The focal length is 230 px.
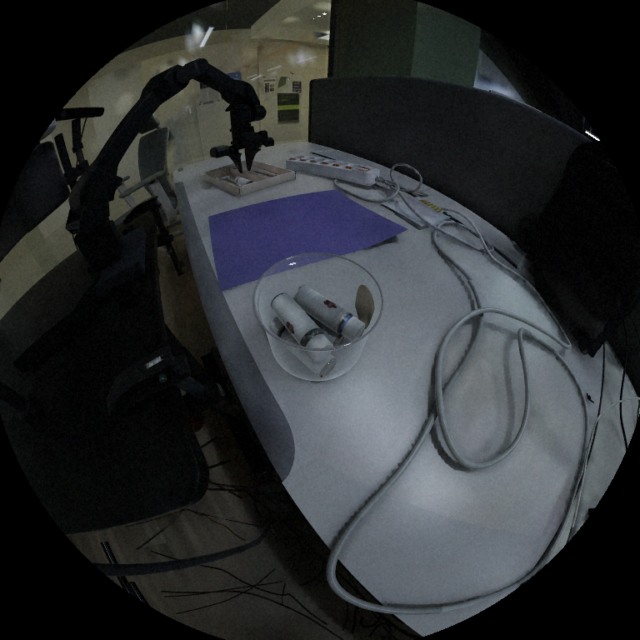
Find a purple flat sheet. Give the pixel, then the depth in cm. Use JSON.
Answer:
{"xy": [328, 218], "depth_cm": 42.0}

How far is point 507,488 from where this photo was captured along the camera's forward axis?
0.462ft

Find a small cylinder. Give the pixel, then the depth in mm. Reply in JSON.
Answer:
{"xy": [325, 312], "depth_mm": 219}

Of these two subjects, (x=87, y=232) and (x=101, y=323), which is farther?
(x=101, y=323)

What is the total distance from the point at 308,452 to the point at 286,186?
1.960ft

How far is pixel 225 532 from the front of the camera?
1.809 feet

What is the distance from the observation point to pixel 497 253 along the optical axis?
40.4 centimetres

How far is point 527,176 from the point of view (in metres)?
0.34

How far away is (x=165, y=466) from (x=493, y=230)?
80.5 centimetres

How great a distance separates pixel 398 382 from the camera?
22.5cm

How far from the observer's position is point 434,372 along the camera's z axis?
0.762 feet

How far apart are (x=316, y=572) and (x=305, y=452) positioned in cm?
85.8

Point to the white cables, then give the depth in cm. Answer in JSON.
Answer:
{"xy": [442, 393], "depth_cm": 20.2}

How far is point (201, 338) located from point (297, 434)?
3.488ft

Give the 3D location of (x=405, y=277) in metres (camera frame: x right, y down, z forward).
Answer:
(0.128, -0.063, 0.324)

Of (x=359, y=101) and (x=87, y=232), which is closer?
(x=87, y=232)

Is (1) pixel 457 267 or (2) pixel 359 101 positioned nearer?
(1) pixel 457 267

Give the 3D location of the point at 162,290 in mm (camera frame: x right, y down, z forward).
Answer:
(-1048, -197, 1278)

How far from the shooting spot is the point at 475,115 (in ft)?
1.17

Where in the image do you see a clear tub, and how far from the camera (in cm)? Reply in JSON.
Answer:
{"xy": [353, 279], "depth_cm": 23.2}

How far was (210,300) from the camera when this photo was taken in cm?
29.2
